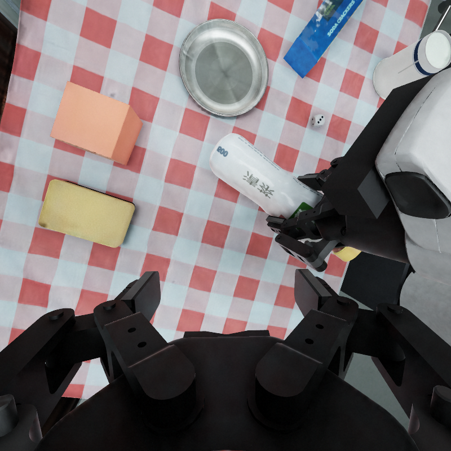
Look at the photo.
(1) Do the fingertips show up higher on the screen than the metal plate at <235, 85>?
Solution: no
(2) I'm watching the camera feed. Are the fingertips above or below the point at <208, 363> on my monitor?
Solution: above
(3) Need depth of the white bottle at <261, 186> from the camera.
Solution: approx. 27.7 cm
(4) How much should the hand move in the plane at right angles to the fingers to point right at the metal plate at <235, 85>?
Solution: right by 1.2 cm; up by 21.3 cm
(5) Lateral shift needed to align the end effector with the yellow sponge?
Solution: left by 21.0 cm
